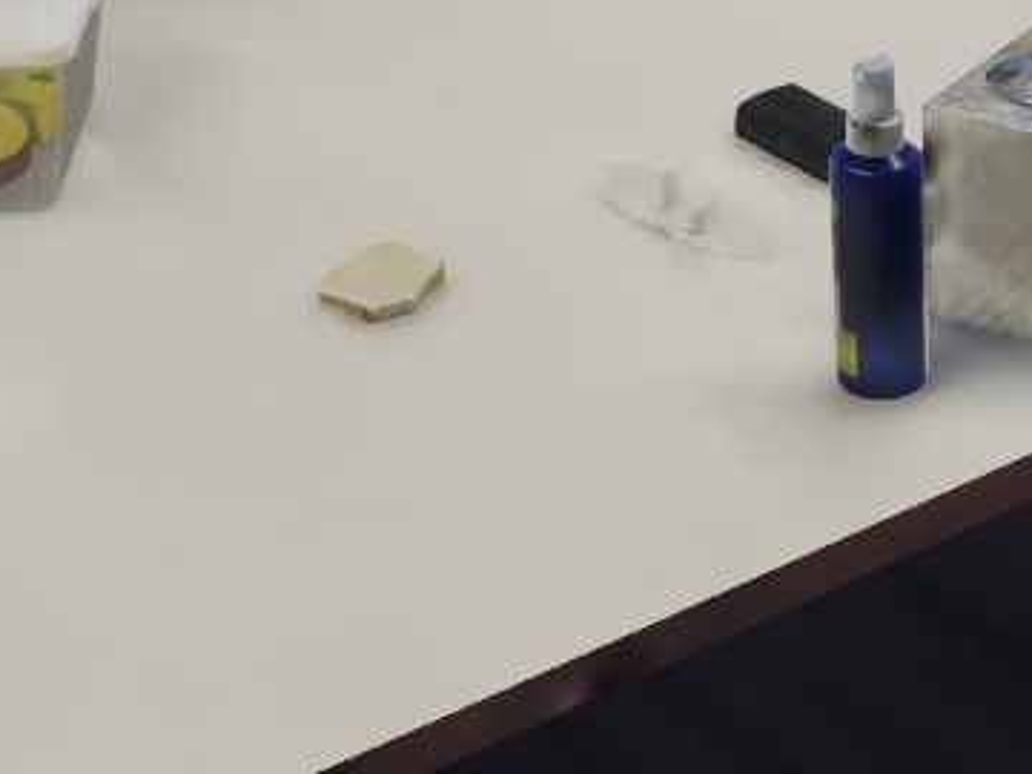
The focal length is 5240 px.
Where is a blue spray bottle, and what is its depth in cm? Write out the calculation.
Location: (861, 213)
Opposite edges: (831, 229), (925, 226)
Size in the image = sqrt((925 - 831)**2 + (229 - 226)**2) = 94 px
Actual size ~ 5.0 cm
Distance = focal length * actual size / size in the image = 5240 * 5.0 / 94 = 278.7 cm
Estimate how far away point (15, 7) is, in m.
3.048
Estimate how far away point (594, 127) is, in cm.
312.4
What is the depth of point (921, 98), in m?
3.136
